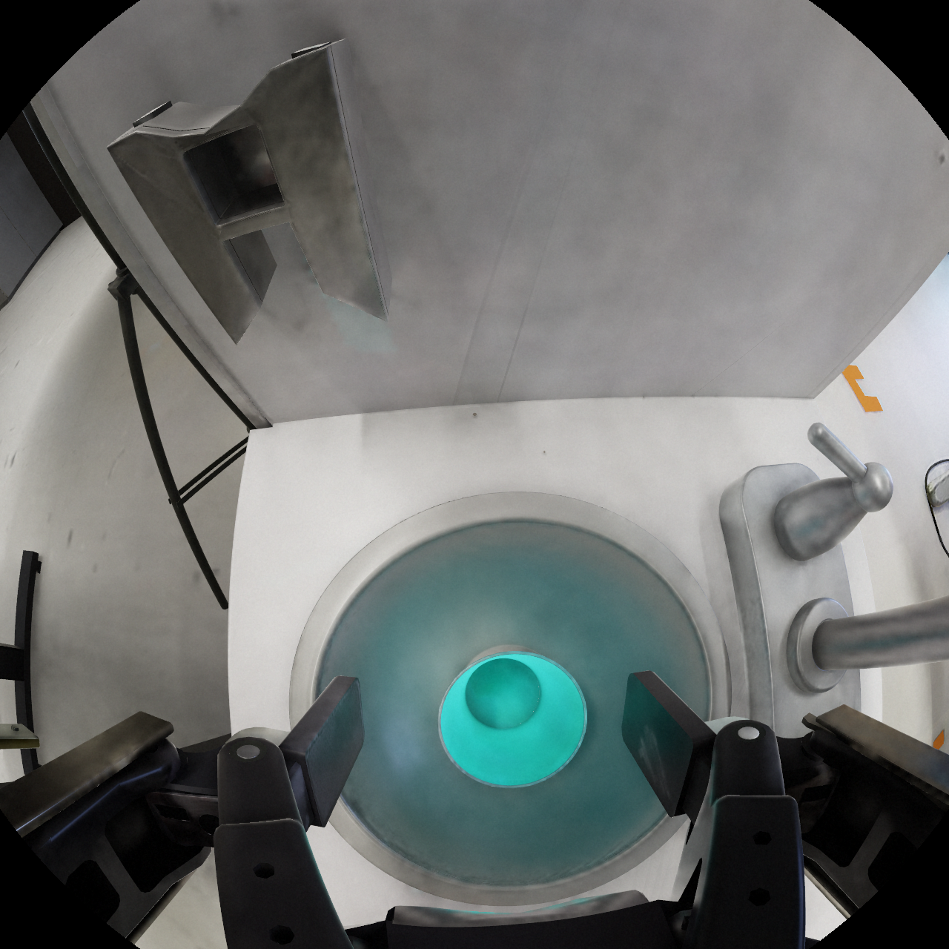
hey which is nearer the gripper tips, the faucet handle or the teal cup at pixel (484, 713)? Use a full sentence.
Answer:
Comparing distances from the fingertips to the faucet handle and to the teal cup at pixel (484, 713), the shorter one belongs to the teal cup.
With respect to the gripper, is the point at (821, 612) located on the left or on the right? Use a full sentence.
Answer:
Measured against the claw, the point at (821, 612) lies right.
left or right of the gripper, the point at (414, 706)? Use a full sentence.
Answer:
In the photo, the point at (414, 706) is found to the left of the gripper.
